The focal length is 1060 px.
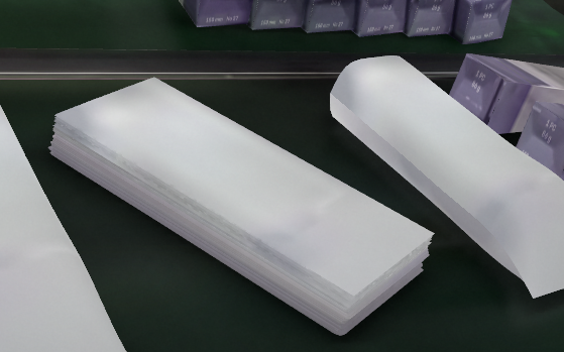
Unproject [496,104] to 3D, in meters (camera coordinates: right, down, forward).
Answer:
(0.159, -0.053, 0.785)

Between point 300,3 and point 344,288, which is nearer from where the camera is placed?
point 344,288

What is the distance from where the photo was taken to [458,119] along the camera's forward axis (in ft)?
2.30

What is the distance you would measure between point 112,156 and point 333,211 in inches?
5.21

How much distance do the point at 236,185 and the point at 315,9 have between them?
0.32 meters

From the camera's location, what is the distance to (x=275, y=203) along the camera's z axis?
0.60 m

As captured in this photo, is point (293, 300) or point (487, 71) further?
point (487, 71)

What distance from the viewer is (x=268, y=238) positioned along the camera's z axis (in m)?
0.57

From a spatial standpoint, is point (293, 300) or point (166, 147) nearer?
point (293, 300)

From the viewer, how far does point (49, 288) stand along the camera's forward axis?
0.48 meters

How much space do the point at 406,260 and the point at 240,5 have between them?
0.35 meters

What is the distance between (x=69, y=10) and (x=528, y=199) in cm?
40.5

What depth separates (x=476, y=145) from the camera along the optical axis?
0.68 m

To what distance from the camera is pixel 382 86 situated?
719mm

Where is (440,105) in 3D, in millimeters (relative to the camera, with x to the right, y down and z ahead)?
(106, -47, 711)

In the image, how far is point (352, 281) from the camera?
1.817ft

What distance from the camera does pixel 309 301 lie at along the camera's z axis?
0.56m

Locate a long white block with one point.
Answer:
(217, 164)
